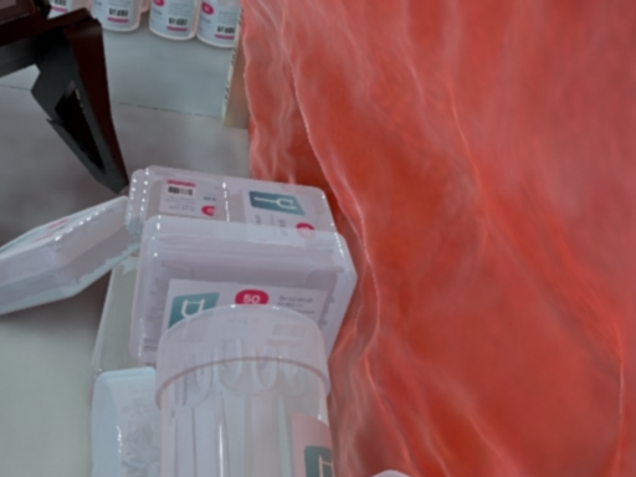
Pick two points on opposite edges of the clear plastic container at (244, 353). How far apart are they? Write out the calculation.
Real span ≈ 5.0 cm
Edges: (156, 361), (323, 347)
Span in pixels = √((323 − 156)² + (361 − 347)²) = 168 px
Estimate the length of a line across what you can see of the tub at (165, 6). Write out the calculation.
Real span ≈ 4.8 cm
Edges: (150, 5), (198, 13)
Span in pixels = √((198 − 150)² + (13 − 5)²) = 49 px
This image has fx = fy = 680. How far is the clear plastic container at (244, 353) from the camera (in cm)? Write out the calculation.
Depth = focal length × real span / span in pixels = 680 × 5.0 / 168 = 20.2 cm
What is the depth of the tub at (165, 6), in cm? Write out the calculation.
Depth = focal length × real span / span in pixels = 680 × 4.8 / 49 = 66.6 cm
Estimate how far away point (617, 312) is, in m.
0.10
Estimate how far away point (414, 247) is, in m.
0.20
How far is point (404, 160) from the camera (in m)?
0.20
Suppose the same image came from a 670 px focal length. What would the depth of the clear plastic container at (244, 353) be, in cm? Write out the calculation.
Depth = focal length × real span / span in pixels = 670 × 5.0 / 168 = 19.9 cm
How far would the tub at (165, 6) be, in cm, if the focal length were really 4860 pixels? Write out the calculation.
Depth = focal length × real span / span in pixels = 4860 × 4.8 / 49 = 476.1 cm
